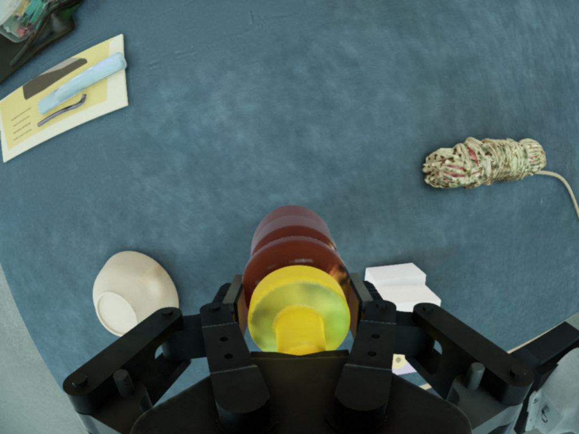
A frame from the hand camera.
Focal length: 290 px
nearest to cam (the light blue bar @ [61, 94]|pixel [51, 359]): light blue bar @ [61, 94]
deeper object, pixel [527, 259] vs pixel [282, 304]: pixel [527, 259]
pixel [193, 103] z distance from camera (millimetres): 279
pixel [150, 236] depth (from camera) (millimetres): 306
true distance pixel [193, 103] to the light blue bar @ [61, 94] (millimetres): 183
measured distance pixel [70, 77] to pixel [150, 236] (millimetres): 234
